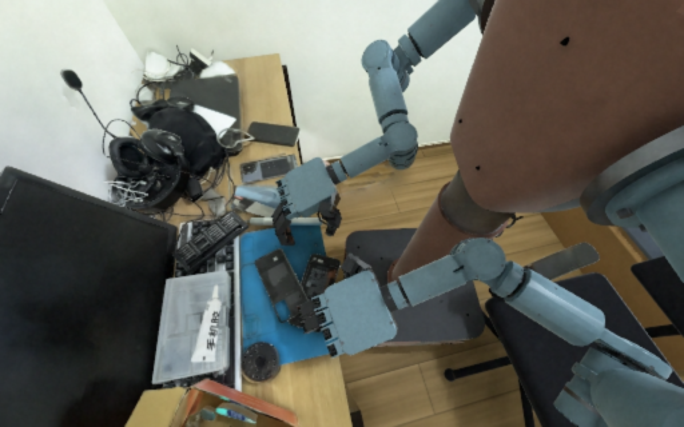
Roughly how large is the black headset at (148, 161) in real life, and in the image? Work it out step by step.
Actual span ≈ 20.5 cm
Opposite edges: (147, 130), (150, 213)
Apparent span = √((150 - 147)² + (213 - 130)²) = 83 px
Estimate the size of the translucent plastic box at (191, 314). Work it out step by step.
Actual span ≈ 18.1 cm
Opposite edges: (190, 376), (192, 275)
Apparent span = √((192 - 190)² + (376 - 275)²) = 101 px
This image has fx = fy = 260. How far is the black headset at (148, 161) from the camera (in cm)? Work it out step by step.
Distance from the camera = focal length · actual span / apparent span = 260 · 20.5 / 83 = 64.2 cm
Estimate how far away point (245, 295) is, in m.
0.583
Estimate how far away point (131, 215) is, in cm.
55.2
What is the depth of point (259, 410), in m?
0.399
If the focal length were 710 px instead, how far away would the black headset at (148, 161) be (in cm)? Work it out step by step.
Distance from the camera = focal length · actual span / apparent span = 710 · 20.5 / 83 = 175.4 cm
